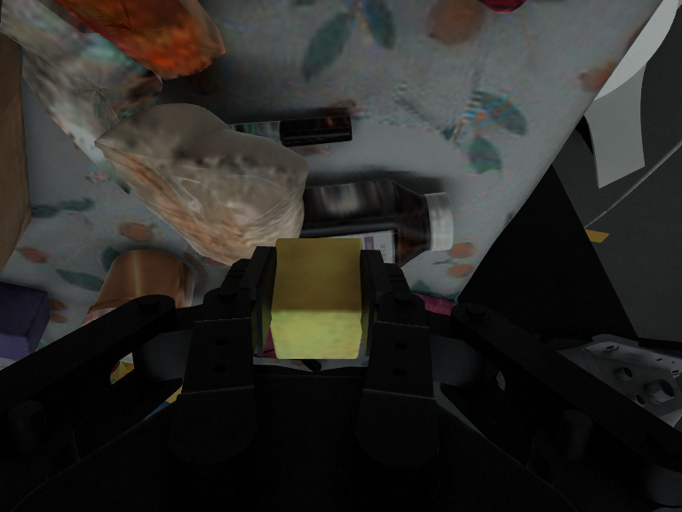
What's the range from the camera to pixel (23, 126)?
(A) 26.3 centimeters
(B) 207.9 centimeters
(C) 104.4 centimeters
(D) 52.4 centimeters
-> (A) 26.3 centimeters
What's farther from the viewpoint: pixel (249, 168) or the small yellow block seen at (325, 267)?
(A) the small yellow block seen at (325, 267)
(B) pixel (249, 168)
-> (B) pixel (249, 168)
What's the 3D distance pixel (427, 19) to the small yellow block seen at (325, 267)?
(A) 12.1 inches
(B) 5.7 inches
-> (B) 5.7 inches
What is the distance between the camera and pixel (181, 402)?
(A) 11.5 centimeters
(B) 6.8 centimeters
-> (B) 6.8 centimeters
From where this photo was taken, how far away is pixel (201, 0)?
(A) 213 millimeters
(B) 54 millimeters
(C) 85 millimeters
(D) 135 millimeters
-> (A) 213 millimeters
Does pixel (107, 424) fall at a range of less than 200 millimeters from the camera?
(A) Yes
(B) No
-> (A) Yes
